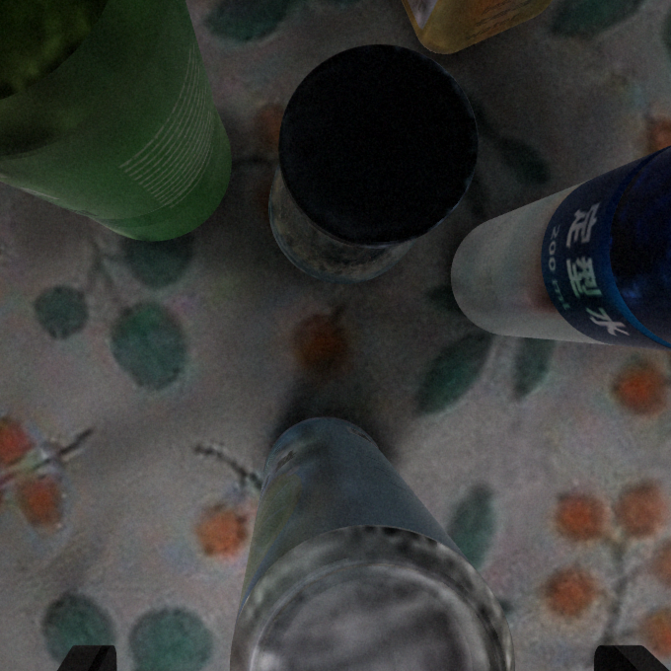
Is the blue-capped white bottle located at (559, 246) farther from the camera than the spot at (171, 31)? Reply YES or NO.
YES
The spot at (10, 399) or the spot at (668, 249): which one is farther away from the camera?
spot at (10, 399)
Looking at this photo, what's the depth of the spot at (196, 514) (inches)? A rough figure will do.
11
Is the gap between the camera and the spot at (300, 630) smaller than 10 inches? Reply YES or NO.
YES
